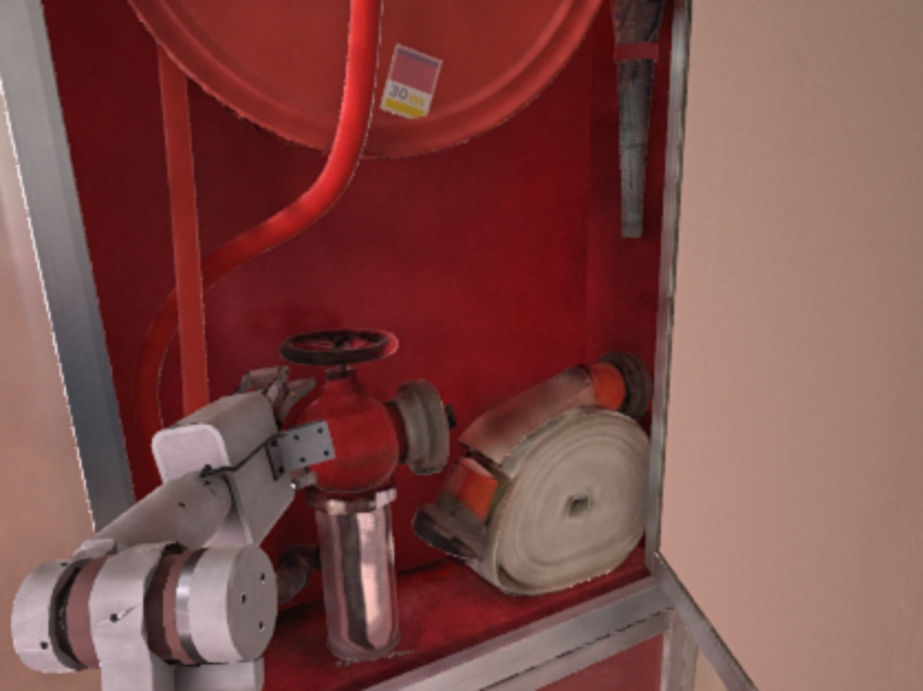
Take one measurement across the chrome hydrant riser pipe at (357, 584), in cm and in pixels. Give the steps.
Physical size ≈ 7.7 cm
Edges: (323, 589), (393, 580)
Size in the image = √((393 - 323)² + (589 - 580)²) = 71 px
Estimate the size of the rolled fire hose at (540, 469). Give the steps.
Physical size ≈ 26.6 cm
Edges: (506, 400), (594, 577)
Size in the image = √((594 - 506)² + (577 - 400)²) = 198 px
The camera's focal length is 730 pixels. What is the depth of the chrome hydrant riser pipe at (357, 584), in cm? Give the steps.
Distance = focal length · physical size / size in the image = 730 · 7.7 / 71 = 79.2 cm
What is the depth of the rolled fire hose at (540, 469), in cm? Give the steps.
Distance = focal length · physical size / size in the image = 730 · 26.6 / 198 = 98.1 cm
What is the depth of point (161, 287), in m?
0.75
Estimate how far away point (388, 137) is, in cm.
61.7
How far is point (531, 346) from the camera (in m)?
1.02
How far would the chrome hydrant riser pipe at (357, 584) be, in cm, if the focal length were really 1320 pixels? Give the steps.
Distance = focal length · physical size / size in the image = 1320 · 7.7 / 71 = 143.2 cm
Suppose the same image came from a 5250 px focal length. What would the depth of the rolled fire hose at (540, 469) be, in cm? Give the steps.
Distance = focal length · physical size / size in the image = 5250 · 26.6 / 198 = 705.3 cm
